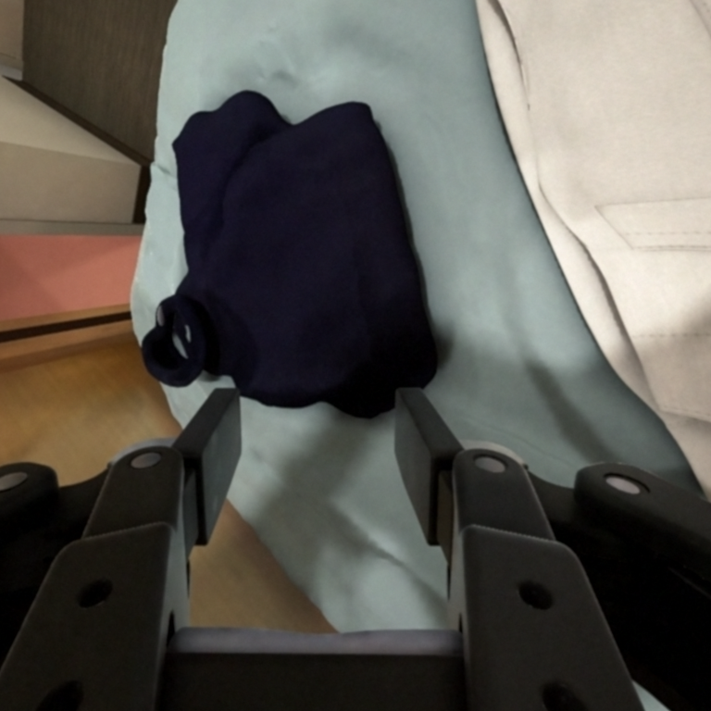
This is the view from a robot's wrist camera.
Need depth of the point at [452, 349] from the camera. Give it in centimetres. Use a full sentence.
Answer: Along the camera's viewing axis, the point at [452, 349] is 22.9 cm out.
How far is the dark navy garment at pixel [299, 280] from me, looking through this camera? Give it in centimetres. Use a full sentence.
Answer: From where the picture was taken, the dark navy garment at pixel [299, 280] is about 22.6 cm away.
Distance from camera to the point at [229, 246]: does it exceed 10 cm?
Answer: Yes.
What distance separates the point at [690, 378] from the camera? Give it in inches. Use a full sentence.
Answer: Seen from the camera, the point at [690, 378] lies at a depth of 6.2 in.
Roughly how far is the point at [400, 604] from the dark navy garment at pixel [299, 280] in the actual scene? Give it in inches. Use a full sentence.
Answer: From the point at [400, 604] to the dark navy garment at pixel [299, 280] it is 9.5 in.
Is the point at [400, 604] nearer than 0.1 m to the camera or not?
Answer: No.
